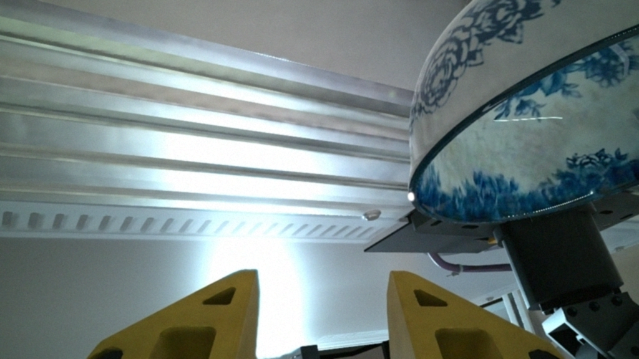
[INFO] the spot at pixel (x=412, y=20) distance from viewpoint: 17.6 centimetres
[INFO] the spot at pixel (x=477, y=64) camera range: 12.3 centimetres
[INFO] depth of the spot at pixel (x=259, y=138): 23.3 centimetres
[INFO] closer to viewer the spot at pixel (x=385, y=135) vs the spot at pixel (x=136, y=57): the spot at pixel (x=136, y=57)
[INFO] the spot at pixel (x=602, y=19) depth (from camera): 10.4 centimetres
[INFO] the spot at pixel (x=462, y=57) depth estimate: 12.8 centimetres
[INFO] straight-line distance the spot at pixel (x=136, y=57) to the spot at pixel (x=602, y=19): 14.7 centimetres
